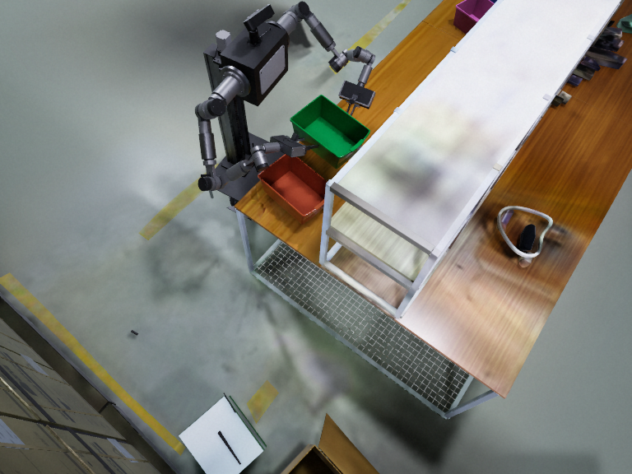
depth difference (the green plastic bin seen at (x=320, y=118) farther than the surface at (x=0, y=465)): 4.1 feet
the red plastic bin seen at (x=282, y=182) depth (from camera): 7.8 feet
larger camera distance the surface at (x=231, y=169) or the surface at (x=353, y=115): the surface at (x=353, y=115)
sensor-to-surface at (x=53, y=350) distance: 8.6 feet
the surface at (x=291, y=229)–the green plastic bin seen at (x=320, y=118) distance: 1.9 feet
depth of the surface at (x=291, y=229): 7.4 feet
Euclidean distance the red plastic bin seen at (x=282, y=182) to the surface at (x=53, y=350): 5.4 feet
